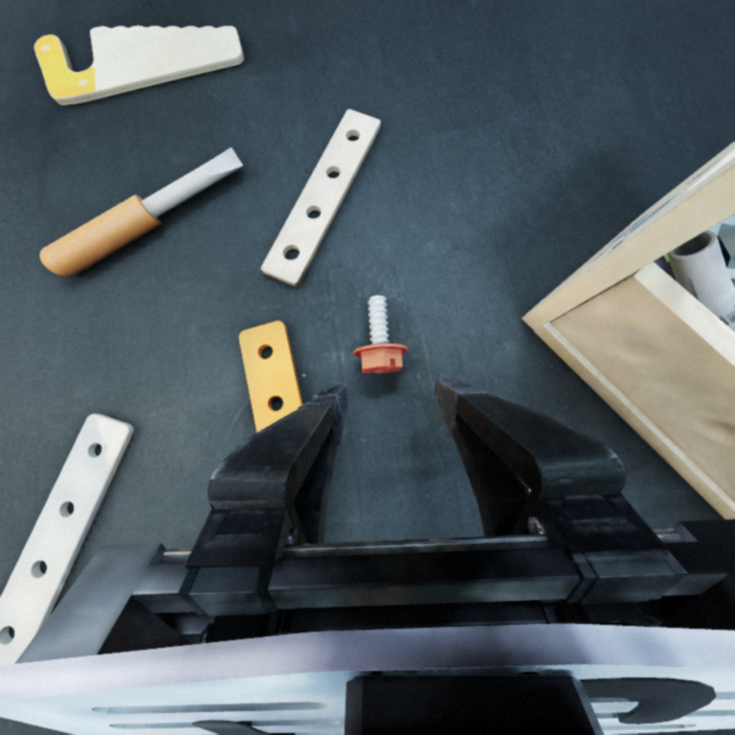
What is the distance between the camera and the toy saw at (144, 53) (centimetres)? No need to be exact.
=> 24
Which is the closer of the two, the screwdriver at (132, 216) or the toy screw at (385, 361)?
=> toy screw
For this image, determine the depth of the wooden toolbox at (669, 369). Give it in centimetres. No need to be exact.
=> 14
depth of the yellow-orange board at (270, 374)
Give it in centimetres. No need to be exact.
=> 19
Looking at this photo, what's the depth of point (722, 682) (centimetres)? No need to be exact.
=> 4
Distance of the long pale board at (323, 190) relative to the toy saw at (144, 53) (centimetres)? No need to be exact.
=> 21
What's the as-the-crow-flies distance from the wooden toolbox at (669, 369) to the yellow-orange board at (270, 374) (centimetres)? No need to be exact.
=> 22
